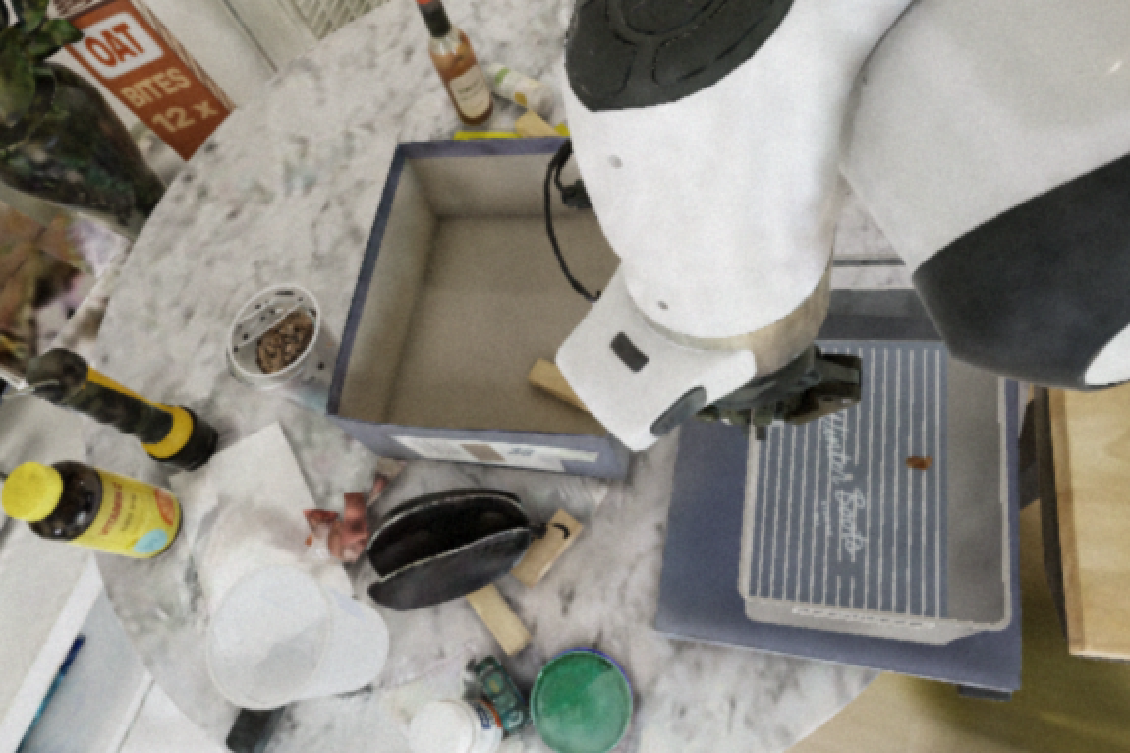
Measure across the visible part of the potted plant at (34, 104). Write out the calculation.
True size ≈ 22.3 cm
Edges: (7, 186), (63, 20)
Size in pixels = √((63 − 7)² + (186 − 20)²) = 175 px
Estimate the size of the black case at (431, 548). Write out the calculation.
True size ≈ 16.3 cm
Edges: (371, 564), (534, 523)
Size in pixels = √((534 − 371)² + (564 − 523)²) = 168 px
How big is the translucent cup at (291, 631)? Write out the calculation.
True size ≈ 15.4 cm
Edges: (204, 651), (377, 613)
Size in pixels = √((377 − 204)² + (651 − 613)²) = 177 px
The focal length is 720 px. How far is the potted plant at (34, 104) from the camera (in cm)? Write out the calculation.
Distance = focal length × true size ÷ size in pixels = 720 × 22.3 ÷ 175 = 91.7 cm
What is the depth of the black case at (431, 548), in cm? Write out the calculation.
Distance = focal length × true size ÷ size in pixels = 720 × 16.3 ÷ 168 = 69.9 cm
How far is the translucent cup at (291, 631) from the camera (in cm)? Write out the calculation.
Distance = focal length × true size ÷ size in pixels = 720 × 15.4 ÷ 177 = 62.6 cm
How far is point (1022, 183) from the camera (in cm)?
19.0
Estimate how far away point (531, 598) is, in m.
0.681
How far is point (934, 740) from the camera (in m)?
1.198
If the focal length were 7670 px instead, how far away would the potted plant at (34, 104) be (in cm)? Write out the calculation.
Distance = focal length × true size ÷ size in pixels = 7670 × 22.3 ÷ 175 = 977.4 cm
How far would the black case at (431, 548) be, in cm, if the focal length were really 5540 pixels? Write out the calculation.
Distance = focal length × true size ÷ size in pixels = 5540 × 16.3 ÷ 168 = 537.5 cm
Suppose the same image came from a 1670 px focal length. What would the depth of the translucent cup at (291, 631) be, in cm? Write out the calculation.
Distance = focal length × true size ÷ size in pixels = 1670 × 15.4 ÷ 177 = 145.3 cm
